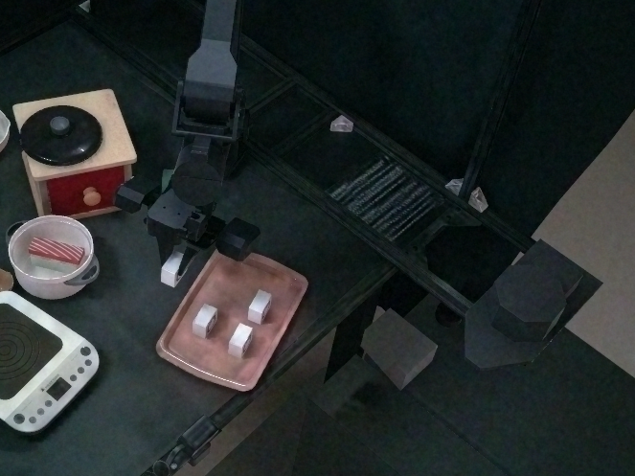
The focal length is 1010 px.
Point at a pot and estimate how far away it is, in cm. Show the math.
Location: (69, 285)
Endpoints: (43, 216), (63, 297)
Size in the image = √((63 − 43)² + (297 − 216)²) = 83 px
Actual size ≈ 12.3 cm
Depth = focal length × actual size ÷ size in the image = 1010 × 12.3 ÷ 83 = 149.7 cm
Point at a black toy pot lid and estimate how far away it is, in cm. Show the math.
Location: (62, 124)
Endpoints: (19, 136), (103, 136)
Size in the image = 103 − 19 = 84 px
Actual size ≈ 11.7 cm
Depth = focal length × actual size ÷ size in the image = 1010 × 11.7 ÷ 84 = 140.7 cm
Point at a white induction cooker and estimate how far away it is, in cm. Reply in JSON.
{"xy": [13, 372], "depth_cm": 131.3}
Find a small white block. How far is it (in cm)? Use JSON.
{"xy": [168, 278], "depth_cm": 133.4}
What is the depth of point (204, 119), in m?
1.214
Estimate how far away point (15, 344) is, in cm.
133.7
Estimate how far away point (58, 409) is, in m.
1.302
